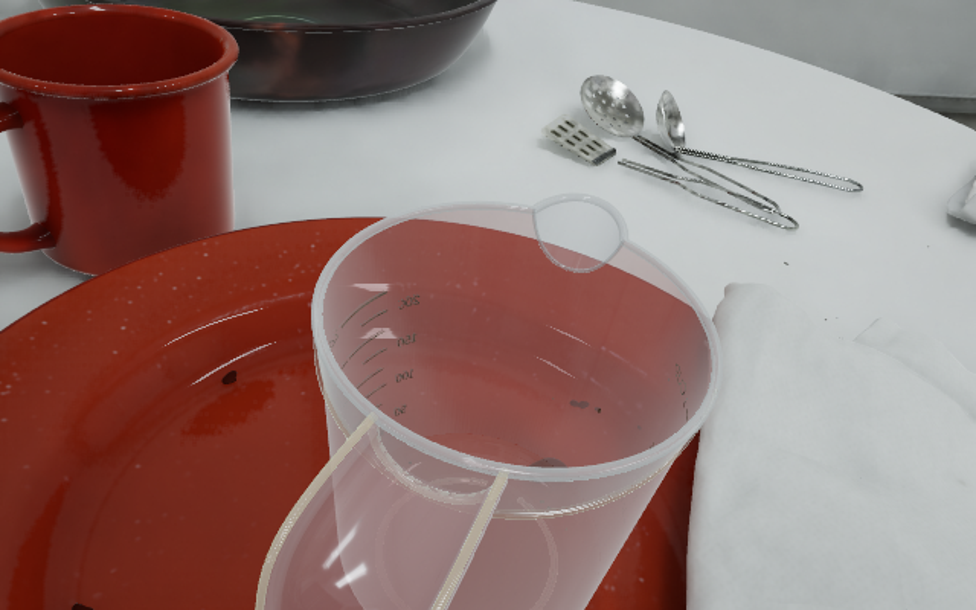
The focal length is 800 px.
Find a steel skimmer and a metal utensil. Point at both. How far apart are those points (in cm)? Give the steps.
Steel skimmer: pixel (621, 93), depth ≈ 50.3 cm
Metal utensil: pixel (590, 153), depth ≈ 45.4 cm
Gap across the image ≈ 5.3 cm
Depth gap = 50.3 − 45.4 = 4.9 cm
Distance = √(gap across the image² + depth gap²) = √(5.3² + 4.9²) = 7.2 cm
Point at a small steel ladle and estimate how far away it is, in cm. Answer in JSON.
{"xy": [668, 118], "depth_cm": 48.3}
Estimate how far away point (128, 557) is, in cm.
20.6
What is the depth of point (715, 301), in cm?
35.5
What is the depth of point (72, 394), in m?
0.229
